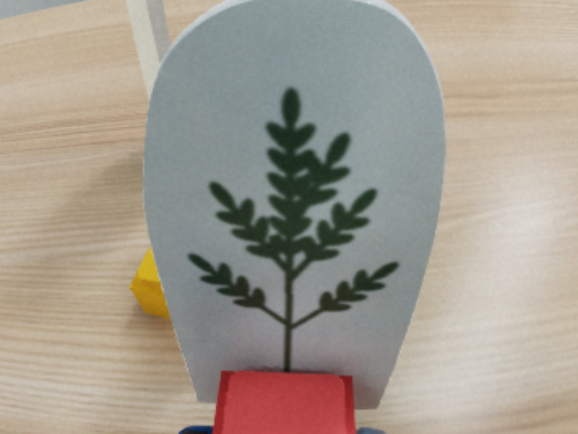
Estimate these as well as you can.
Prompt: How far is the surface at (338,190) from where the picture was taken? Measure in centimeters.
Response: 7.6

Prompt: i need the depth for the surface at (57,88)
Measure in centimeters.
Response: 31.2

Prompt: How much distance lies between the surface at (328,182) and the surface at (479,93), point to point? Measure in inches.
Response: 9.1

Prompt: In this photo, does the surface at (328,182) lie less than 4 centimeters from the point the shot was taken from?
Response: no

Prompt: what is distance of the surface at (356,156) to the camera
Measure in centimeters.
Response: 7.2

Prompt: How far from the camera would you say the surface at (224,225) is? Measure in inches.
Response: 3.2

